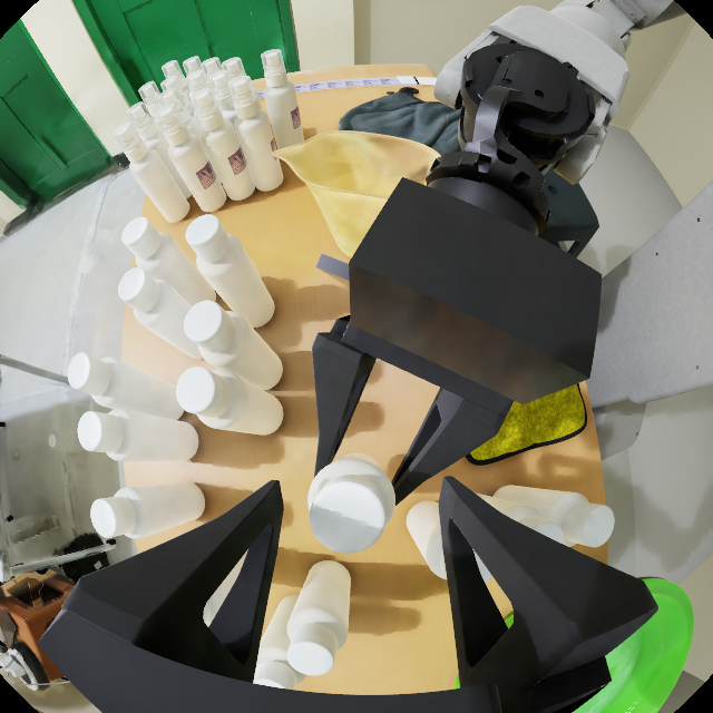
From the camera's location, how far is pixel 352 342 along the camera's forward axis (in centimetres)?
12.2

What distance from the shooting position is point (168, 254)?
222 millimetres

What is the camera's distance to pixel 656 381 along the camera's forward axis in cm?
28.5

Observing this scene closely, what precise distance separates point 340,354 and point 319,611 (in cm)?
15.7

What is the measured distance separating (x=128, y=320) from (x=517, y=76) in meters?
0.411

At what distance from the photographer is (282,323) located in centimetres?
31.2

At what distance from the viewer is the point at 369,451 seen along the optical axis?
0.279 meters

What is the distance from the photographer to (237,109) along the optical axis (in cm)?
24.3

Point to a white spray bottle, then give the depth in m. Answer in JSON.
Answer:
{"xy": [261, 149], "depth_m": 0.293}

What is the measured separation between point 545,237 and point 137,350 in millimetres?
918

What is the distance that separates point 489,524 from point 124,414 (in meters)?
0.226

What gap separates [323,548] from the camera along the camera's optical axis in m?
0.256

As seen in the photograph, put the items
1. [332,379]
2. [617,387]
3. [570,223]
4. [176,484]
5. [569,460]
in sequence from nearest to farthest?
[332,379] → [176,484] → [569,460] → [617,387] → [570,223]

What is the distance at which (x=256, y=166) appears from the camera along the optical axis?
1.034 feet

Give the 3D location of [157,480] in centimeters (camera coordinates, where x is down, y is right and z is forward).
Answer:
(12.4, -19.9, 27.1)

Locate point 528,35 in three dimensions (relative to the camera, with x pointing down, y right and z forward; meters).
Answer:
(-0.187, 0.100, 0.106)

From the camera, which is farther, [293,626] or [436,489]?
[436,489]

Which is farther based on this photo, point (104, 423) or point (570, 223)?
point (570, 223)
